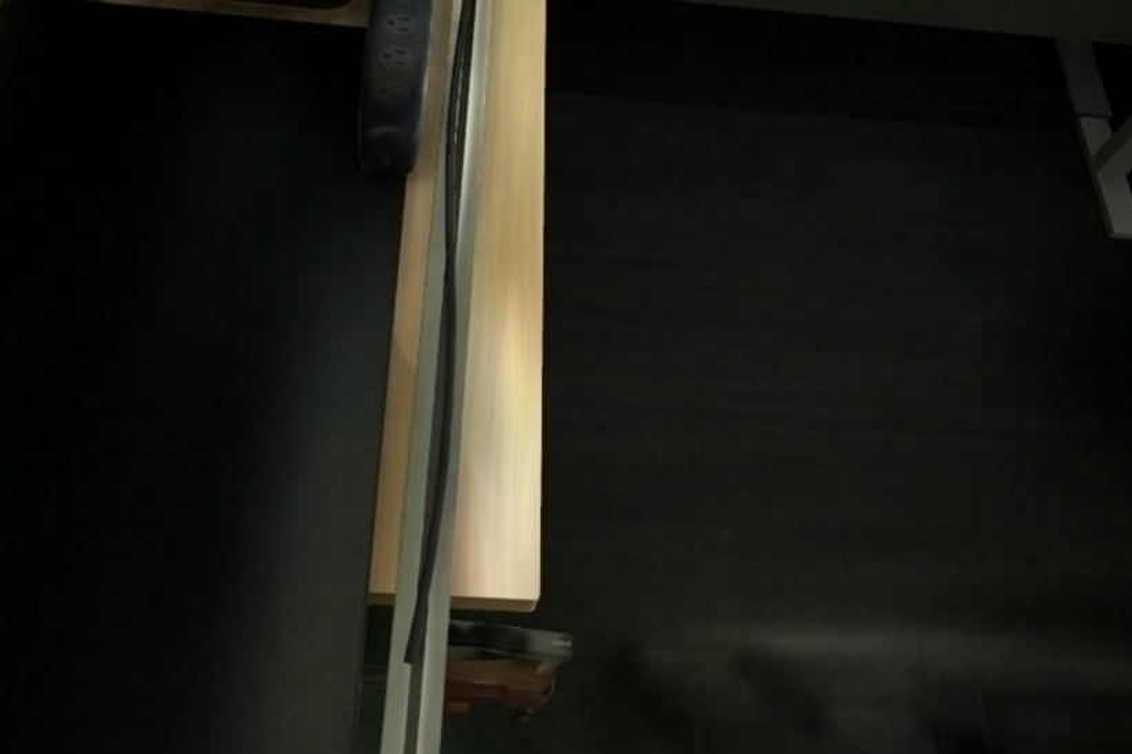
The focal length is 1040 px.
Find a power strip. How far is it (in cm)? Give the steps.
Position in the image: (386, 99)
Edges: (361, 83), (425, 90)
Apparent span = √((425 − 361)² + (90 − 83)²) = 64 px
Actual span ≈ 5.4 cm
Depth = focal length × actual span ÷ apparent span = 1040 × 5.4 ÷ 64 = 87.8 cm
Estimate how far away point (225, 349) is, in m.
0.81
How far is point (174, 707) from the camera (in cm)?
68.1
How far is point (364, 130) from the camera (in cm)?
86.1
